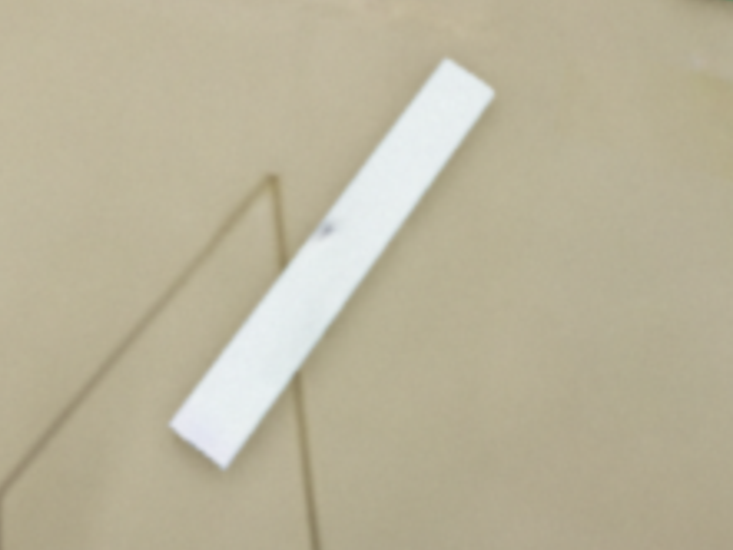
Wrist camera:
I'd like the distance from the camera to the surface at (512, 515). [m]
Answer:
0.285 m
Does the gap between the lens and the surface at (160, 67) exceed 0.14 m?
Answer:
yes
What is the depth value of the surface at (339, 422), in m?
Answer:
0.290 m
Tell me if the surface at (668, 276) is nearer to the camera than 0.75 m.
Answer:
yes
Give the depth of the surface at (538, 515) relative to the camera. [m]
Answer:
0.286 m
